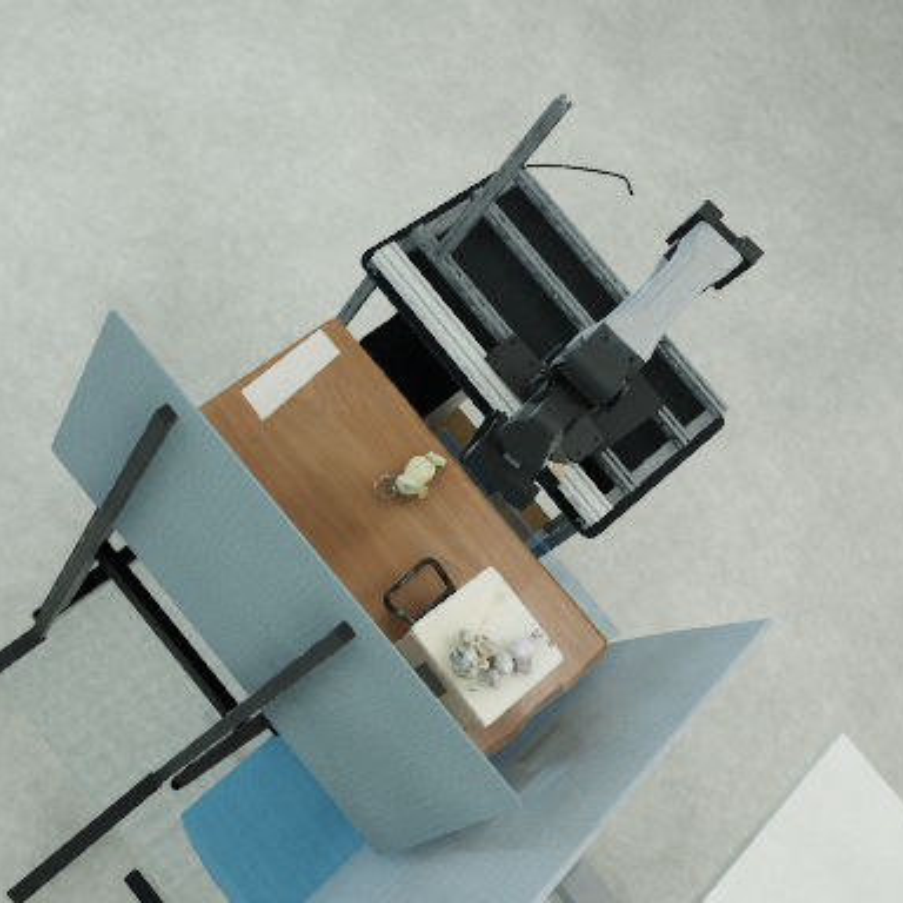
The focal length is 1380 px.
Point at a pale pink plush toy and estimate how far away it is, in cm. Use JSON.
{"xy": [518, 650], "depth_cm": 167.6}
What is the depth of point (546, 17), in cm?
328.3
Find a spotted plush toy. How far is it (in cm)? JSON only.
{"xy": [478, 647], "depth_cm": 166.0}
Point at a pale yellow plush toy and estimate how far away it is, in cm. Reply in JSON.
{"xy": [417, 469], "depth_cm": 185.0}
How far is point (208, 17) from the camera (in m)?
2.934
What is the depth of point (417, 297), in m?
1.957
